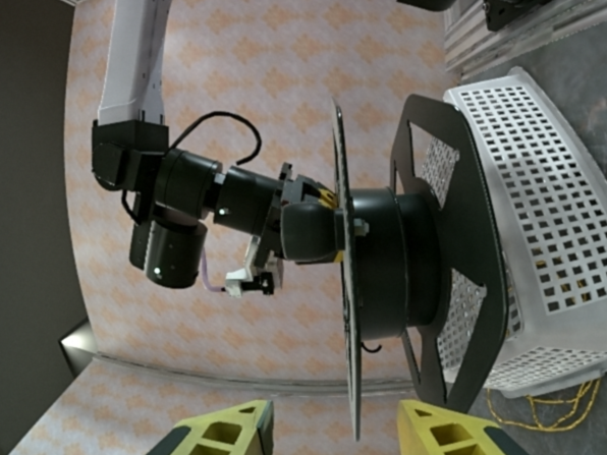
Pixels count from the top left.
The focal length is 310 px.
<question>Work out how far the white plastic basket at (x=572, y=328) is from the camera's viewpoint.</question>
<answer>5.3 inches</answer>
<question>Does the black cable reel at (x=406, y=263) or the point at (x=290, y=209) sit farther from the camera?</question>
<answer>the black cable reel at (x=406, y=263)</answer>
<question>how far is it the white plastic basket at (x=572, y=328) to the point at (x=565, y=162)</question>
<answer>5.8 inches</answer>
